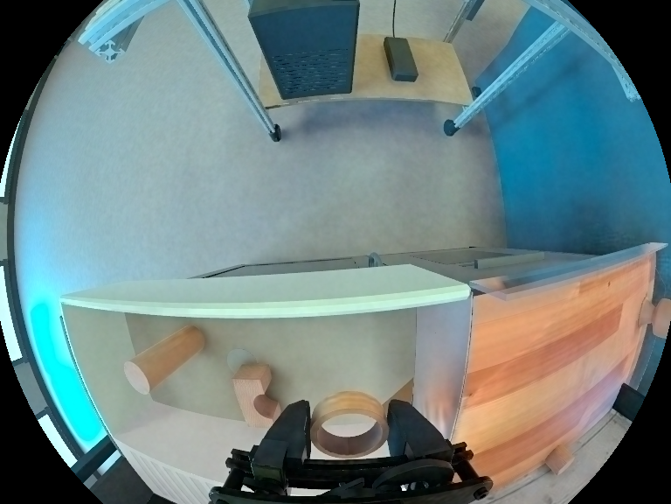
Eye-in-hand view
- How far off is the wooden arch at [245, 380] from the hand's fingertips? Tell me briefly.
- Roughly 110 millimetres.
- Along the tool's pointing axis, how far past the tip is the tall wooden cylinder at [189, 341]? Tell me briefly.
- About 69 millimetres along the axis.
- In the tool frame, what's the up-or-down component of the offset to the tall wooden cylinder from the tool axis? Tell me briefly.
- 13 millimetres up in the wrist view.
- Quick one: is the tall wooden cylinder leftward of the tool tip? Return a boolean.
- True
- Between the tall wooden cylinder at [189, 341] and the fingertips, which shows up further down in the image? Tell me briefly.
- In the image, the fingertips appear further down.
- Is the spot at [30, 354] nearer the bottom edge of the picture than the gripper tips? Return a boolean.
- False.
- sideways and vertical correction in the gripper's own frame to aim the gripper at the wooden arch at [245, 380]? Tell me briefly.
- You'd move 85 millimetres left and 16 millimetres down.
